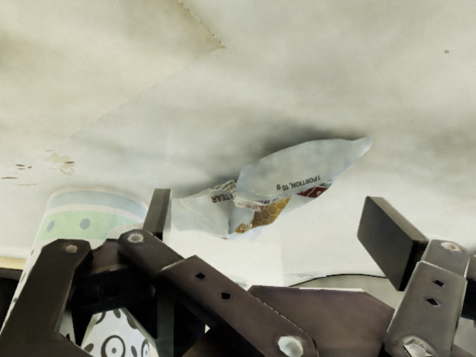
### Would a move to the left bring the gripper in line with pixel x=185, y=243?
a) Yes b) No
a

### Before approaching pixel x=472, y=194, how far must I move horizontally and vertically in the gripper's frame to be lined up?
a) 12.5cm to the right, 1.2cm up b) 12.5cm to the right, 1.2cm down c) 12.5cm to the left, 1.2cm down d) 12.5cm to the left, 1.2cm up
b

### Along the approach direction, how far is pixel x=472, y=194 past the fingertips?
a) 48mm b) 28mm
b

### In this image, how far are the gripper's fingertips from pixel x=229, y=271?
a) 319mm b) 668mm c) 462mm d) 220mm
d

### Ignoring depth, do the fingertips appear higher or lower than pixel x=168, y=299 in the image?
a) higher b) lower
a

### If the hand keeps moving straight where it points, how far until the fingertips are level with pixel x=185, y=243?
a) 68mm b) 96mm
b

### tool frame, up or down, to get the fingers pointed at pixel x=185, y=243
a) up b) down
b

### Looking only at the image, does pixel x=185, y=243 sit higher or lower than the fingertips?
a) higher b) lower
b

